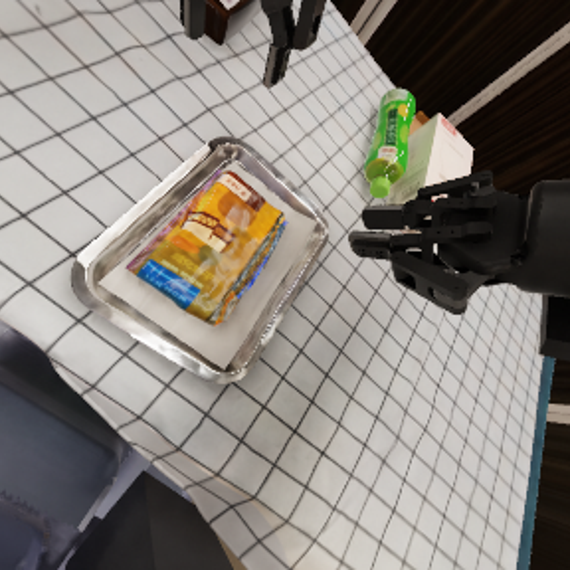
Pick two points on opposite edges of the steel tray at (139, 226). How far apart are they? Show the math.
True size: about 18.6 cm
Edge pixels: (136, 206), (290, 304)
Size in the image = sqrt((290 - 136)^2 + (304 - 206)^2) = 183 px
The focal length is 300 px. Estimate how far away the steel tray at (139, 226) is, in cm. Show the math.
Depth = focal length * true size / size in the image = 300 * 18.6 / 183 = 30.5 cm
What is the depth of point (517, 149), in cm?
93.2
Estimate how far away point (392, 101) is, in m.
0.511
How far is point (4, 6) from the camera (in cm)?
28.6
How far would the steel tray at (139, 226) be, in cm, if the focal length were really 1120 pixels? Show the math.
Depth = focal length * true size / size in the image = 1120 * 18.6 / 183 = 113.8 cm
